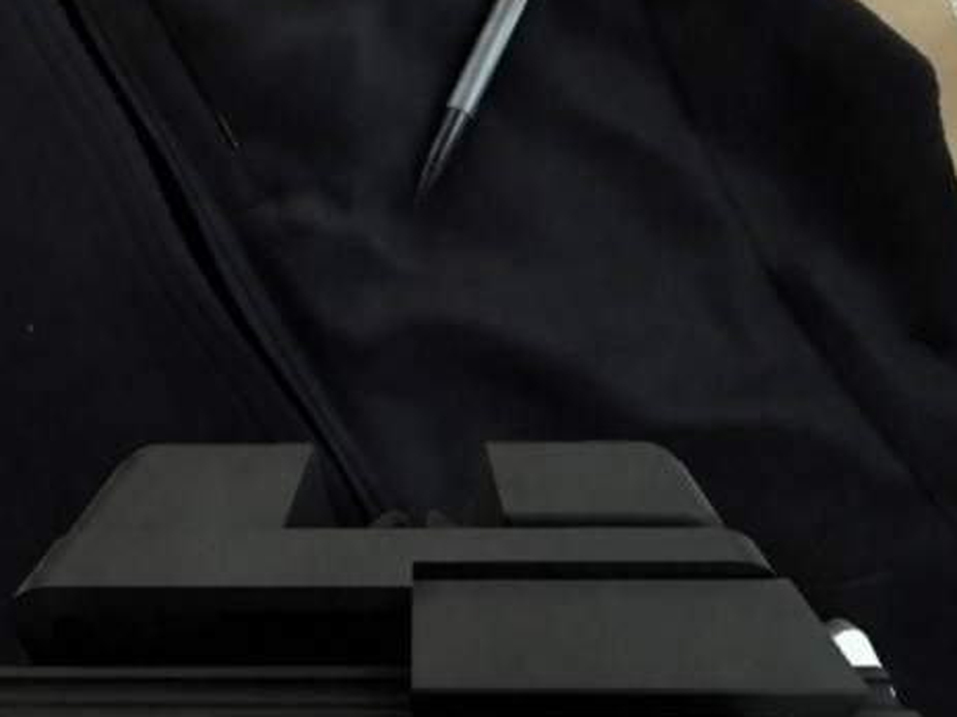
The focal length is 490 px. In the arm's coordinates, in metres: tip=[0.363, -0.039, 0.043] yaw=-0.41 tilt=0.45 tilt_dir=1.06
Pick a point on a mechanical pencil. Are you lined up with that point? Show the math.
Mechanical pencil: pixel (501, 17)
Where the gripper would land: (412, 504)
Error right in the image: about 0.031 m
Error up in the image: about 0.162 m
Image right, in the arm's axes = (cos(yaw), sin(yaw)) = (cos(-0.41), sin(-0.41)) = (0.917, -0.399)
Image up, in the arm's axes = (-sin(yaw), cos(yaw)) = (0.399, 0.917)
Move = error right * image right + error up * image up = 0.031 * (0.917, -0.399) + 0.162 * (0.399, 0.917) = (0.093, 0.136) m
New position = tip + move = (0.363, -0.039) + (0.093, 0.136) = (0.456, 0.097) m
Distance to move = sqrt(0.093^2 + 0.136^2) = 0.165 m
Lined up (within 0.02 m)? 0.165 >= 0.02, so no
